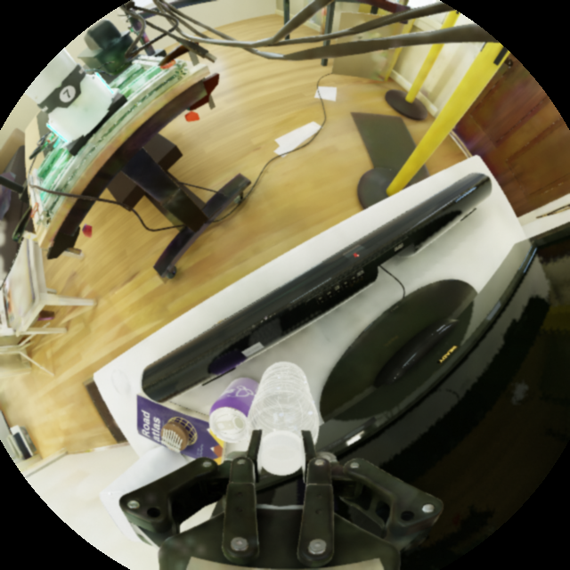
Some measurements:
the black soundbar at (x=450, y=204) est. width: 6.9 centimetres
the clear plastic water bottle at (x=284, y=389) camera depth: 18.1 centimetres
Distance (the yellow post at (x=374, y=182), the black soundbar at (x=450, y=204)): 85.6 centimetres
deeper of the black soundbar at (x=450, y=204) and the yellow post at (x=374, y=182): the yellow post
